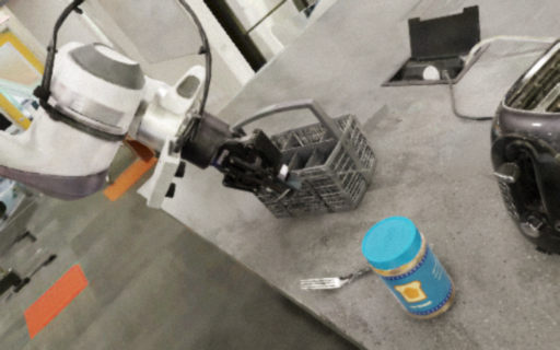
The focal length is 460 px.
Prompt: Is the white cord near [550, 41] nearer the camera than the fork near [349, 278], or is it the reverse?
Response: the fork

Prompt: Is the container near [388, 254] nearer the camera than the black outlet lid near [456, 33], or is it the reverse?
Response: the container

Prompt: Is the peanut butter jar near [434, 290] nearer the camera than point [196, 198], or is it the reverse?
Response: the peanut butter jar near [434, 290]

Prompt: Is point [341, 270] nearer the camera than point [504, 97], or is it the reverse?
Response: point [504, 97]

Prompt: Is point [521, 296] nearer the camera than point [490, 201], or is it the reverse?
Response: point [521, 296]

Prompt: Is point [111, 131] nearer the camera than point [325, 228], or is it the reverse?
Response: point [111, 131]

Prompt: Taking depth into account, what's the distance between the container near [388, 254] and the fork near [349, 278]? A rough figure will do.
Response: roughly 8 inches

